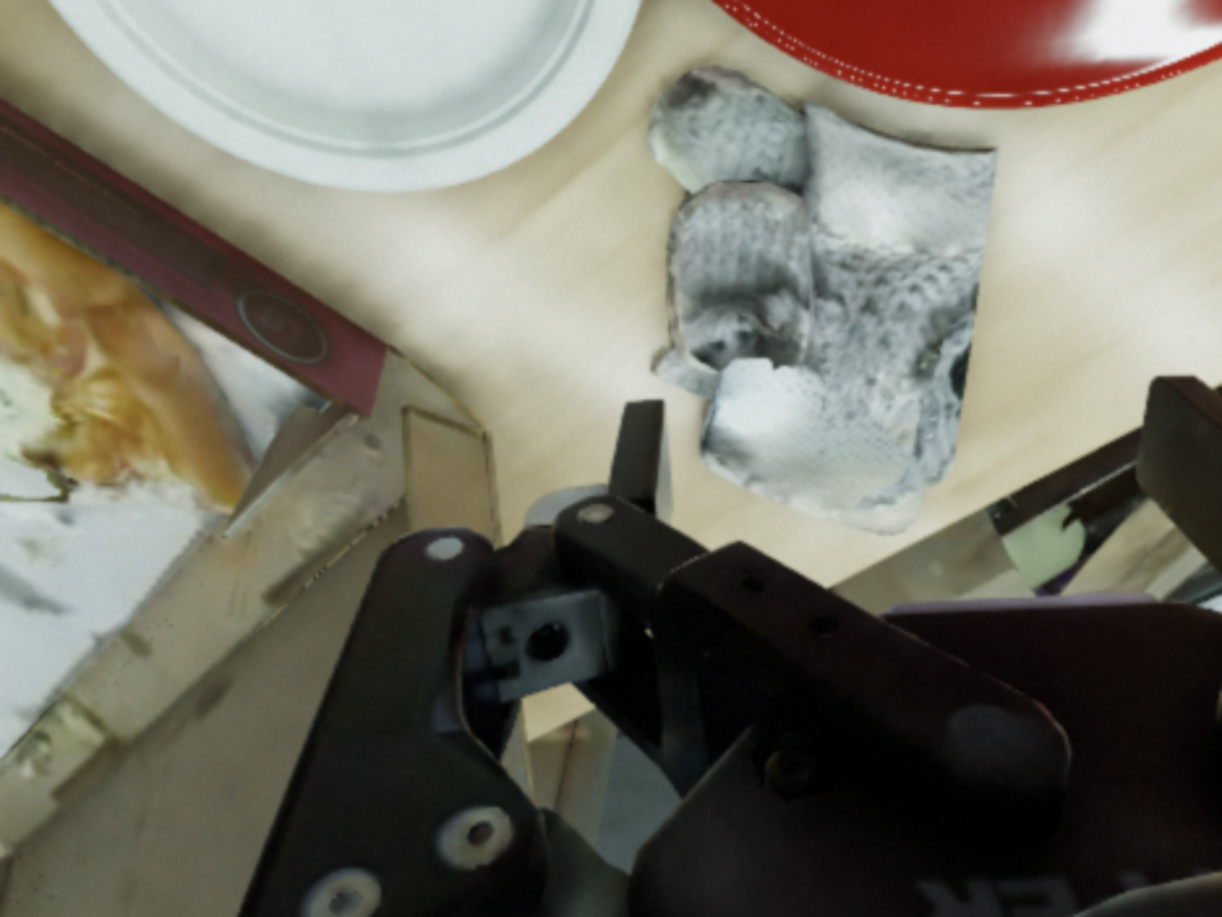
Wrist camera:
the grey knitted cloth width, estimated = 11.1cm
